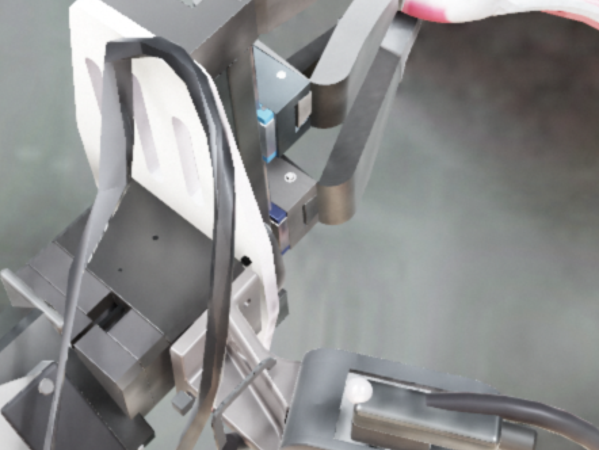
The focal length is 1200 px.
Report the point-to-point distance between the point at (568,133) and the point at (412,386). Answer in cm. No need to be exact. Digits only. 35
Distance, the point at (541,296) to the point at (560,67)? Answer in cm. No need to be exact. Digits only. 11
camera to the point at (22,100) distance pls
Answer in cm. No need to be exact. Digits only. 64
In this picture, how far from the camera is the point at (412,386)? Answer in cm. No need to be exact. Digits only. 28
Is the point at (590,193) less than 100 cm from the camera? Write 1 for yes and 0 for no. 1
How far is the point at (22,100) away from the point at (53,113)? Answer in cm. No need to be exact. Digits only. 2
Please report the distance between the lens and the point at (541,296). Answer in cm. No need to be exact. Digits only. 59
